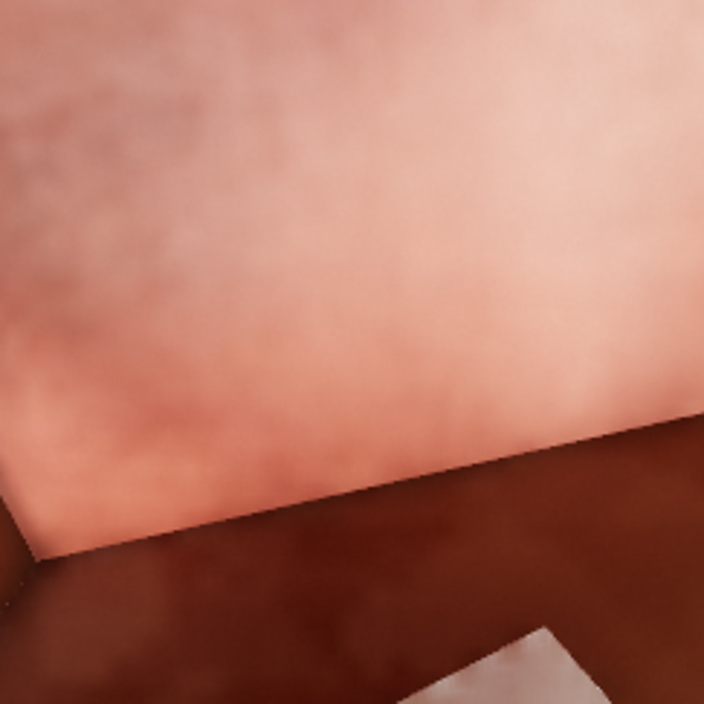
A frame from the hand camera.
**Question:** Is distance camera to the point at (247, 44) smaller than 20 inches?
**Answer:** yep

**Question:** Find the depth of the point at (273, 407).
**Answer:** 10.0 inches

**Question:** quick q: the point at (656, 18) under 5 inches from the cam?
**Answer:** nope

